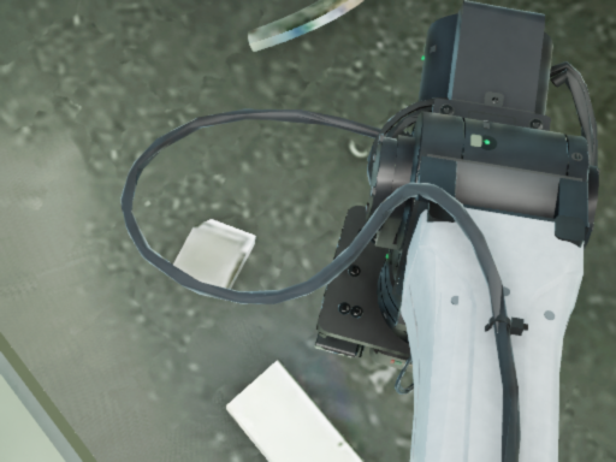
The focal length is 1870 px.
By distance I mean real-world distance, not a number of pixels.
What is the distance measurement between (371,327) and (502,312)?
230 mm

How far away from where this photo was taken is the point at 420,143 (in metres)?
0.71

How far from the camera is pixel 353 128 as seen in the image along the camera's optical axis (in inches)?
36.42

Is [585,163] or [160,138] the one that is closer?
[585,163]

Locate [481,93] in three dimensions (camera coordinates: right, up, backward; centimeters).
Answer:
(7.3, 5.8, -78.5)

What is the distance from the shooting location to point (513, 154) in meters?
0.72

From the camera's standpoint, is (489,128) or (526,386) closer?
(526,386)

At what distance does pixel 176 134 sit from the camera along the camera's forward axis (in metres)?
0.88

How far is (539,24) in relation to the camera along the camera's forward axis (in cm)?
79.6

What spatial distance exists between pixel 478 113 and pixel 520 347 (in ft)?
0.51

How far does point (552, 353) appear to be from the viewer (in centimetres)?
65.8

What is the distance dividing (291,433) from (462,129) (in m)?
0.33

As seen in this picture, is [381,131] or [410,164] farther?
[381,131]

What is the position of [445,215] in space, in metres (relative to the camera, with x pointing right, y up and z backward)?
(0.051, 0.006, -0.690)

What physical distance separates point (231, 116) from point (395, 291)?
0.657 ft

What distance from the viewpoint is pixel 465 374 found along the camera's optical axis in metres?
0.65

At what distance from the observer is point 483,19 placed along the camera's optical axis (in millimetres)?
795
